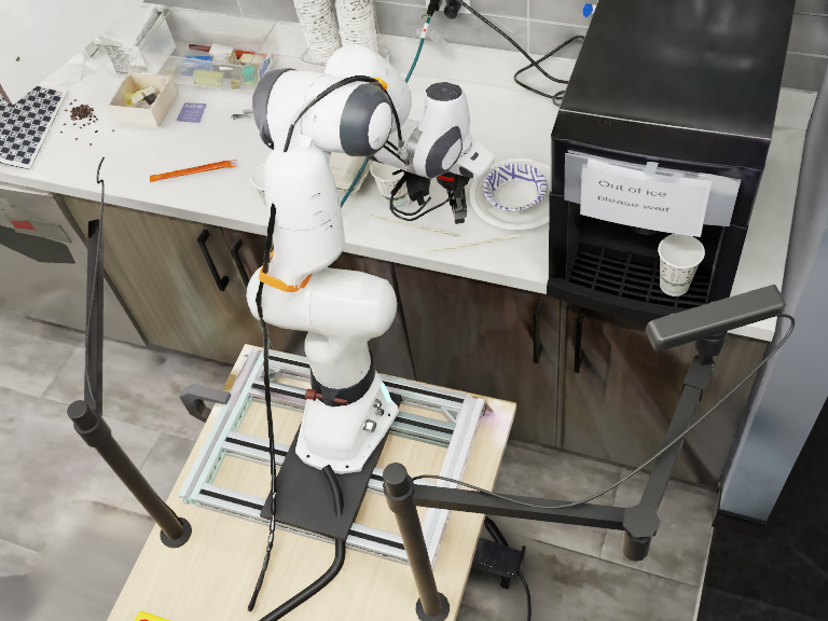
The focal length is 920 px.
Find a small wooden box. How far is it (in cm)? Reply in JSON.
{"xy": [145, 119], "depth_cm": 241.5}
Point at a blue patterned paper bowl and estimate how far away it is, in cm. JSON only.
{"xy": [507, 179], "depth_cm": 216.7}
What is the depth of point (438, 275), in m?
2.138
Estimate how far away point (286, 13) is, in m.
2.447
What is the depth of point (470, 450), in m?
1.755
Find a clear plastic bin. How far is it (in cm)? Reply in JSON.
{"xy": [176, 42], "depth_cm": 258.2}
